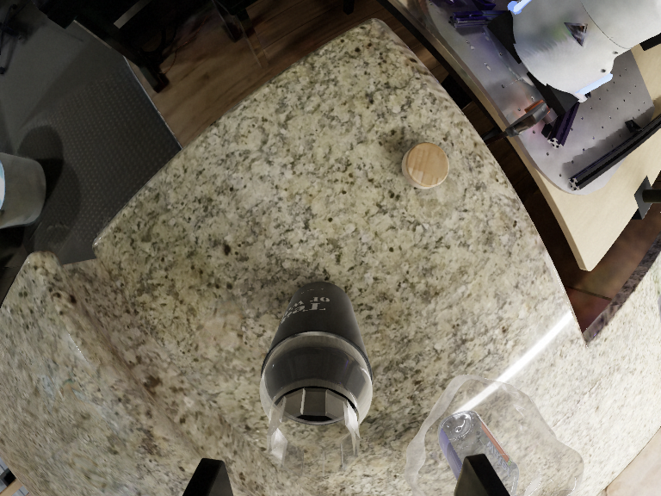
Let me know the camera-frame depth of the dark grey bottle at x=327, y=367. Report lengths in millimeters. It's roughly 154 mm from the lens.
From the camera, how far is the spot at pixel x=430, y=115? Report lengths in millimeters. Estimated at 333 mm.
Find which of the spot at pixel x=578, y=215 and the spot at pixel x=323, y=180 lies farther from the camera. It's the spot at pixel x=578, y=215.
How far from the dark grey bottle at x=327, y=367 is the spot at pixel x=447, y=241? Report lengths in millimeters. The distance is about 245 mm.
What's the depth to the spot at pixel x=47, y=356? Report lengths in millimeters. The depth is 232 mm.
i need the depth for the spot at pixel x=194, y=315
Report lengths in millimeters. Depth: 348 mm.
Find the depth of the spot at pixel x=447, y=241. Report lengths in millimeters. I'd estimate 345 mm.
